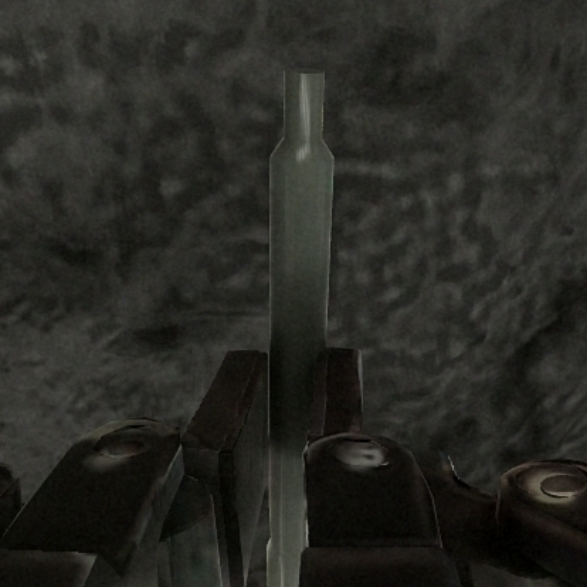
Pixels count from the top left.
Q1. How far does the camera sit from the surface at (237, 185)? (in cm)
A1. It's roughly 16.3 centimetres from the lens.

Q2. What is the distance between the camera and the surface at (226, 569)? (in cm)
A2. Somewhere near 9.0 centimetres.

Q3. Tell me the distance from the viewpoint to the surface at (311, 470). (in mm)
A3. Roughly 70 millimetres from the viewpoint.

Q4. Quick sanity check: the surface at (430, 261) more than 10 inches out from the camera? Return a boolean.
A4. false

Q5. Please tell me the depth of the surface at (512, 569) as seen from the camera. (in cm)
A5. Around 6.4 centimetres.

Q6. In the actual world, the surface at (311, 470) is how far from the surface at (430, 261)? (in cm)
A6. 11.4 centimetres

